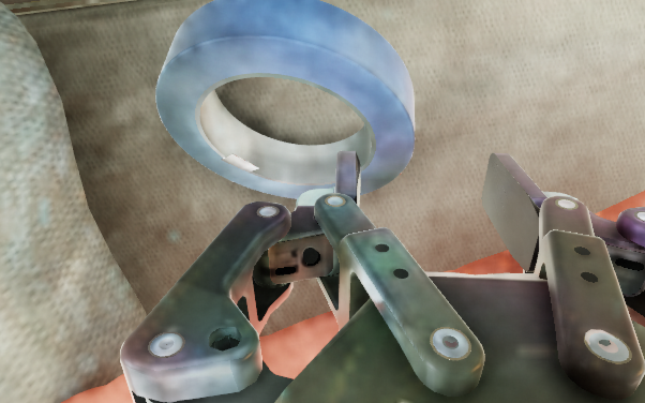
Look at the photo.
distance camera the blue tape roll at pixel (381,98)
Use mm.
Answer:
157 mm.
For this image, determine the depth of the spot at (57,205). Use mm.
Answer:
172 mm.
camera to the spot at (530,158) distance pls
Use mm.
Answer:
261 mm.
